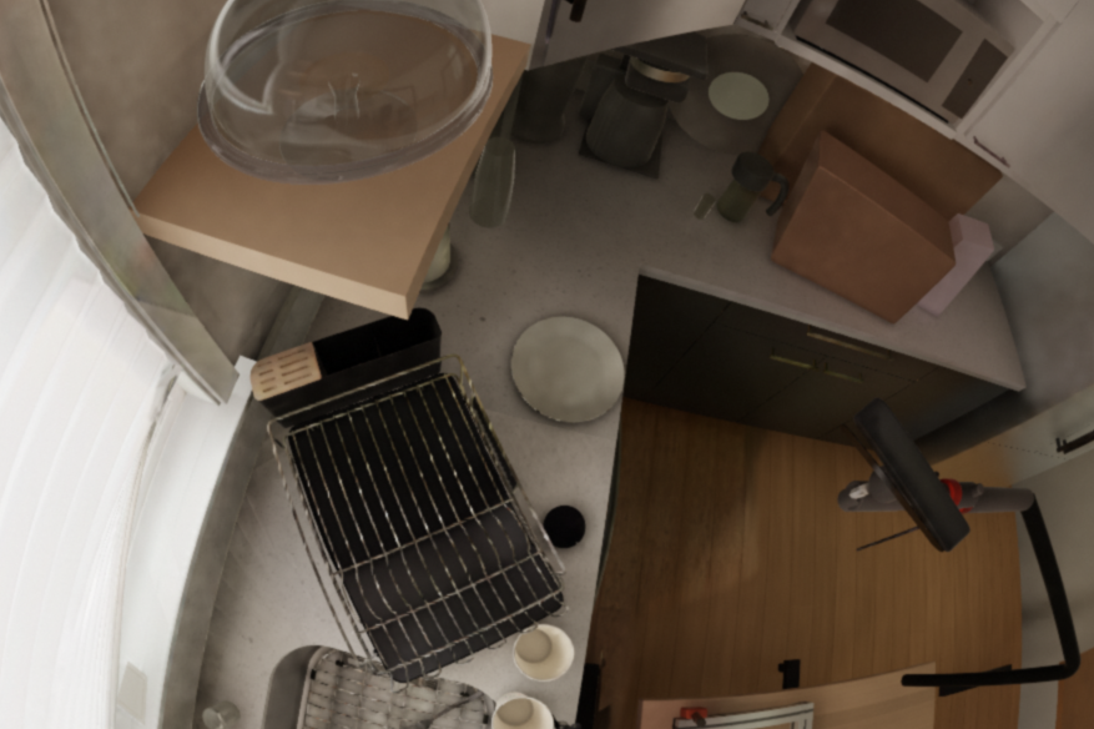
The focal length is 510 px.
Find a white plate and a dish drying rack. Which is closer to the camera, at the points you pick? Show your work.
White plate: pixel (560, 353), depth ≈ 99.7 cm
Dish drying rack: pixel (382, 526), depth ≈ 67.5 cm
Comparison: 67.5 < 99.7
Closer: dish drying rack
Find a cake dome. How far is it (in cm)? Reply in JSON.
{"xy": [367, 8], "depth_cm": 29.2}
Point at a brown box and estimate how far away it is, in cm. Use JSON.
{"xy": [843, 209], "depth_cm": 109.6}
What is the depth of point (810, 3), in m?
0.886
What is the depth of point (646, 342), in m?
1.541
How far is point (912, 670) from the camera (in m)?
0.978
